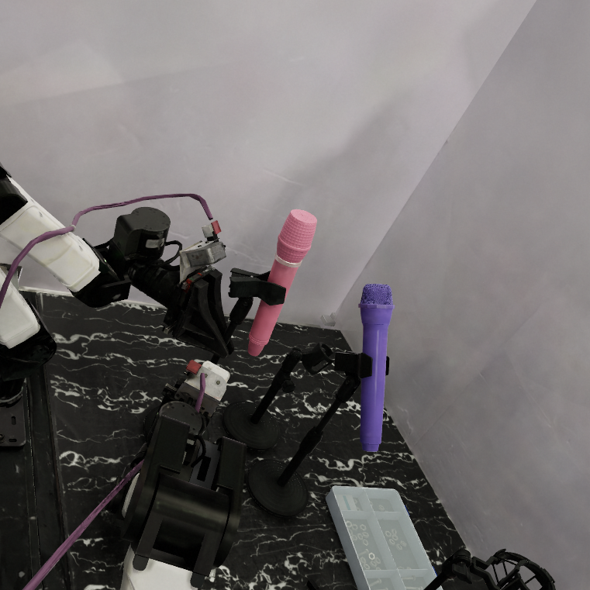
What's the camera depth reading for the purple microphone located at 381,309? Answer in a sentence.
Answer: I'd say 34.9 inches.
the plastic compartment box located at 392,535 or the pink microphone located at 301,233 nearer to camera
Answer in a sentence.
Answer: That would be the pink microphone.
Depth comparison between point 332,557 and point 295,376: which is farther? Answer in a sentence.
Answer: It's point 295,376.
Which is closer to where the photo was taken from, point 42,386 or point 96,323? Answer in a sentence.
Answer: That's point 42,386.
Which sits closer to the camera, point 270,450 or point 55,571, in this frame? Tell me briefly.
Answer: Point 55,571, I think.
